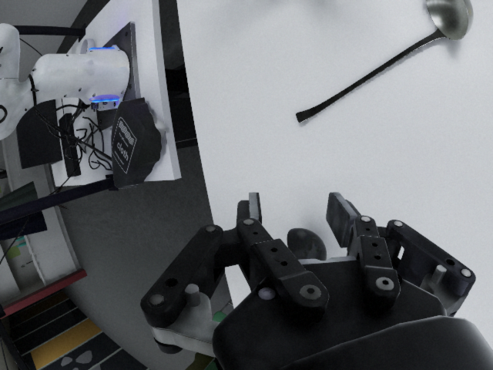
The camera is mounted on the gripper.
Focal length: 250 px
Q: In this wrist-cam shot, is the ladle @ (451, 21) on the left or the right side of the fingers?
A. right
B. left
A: A
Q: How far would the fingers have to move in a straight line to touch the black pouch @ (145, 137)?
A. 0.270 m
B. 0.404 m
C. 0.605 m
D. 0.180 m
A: B
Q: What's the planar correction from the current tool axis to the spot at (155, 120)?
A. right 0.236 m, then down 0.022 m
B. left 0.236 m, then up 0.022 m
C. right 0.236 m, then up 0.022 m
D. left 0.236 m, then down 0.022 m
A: B
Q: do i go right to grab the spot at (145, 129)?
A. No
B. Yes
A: A
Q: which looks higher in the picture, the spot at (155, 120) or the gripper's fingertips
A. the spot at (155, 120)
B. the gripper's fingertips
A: A
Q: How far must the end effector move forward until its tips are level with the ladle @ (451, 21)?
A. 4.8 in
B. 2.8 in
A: A
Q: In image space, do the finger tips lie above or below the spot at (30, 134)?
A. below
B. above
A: A
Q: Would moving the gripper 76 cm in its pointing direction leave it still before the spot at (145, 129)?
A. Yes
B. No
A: B
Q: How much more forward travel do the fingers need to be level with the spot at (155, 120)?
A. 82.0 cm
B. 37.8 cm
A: B
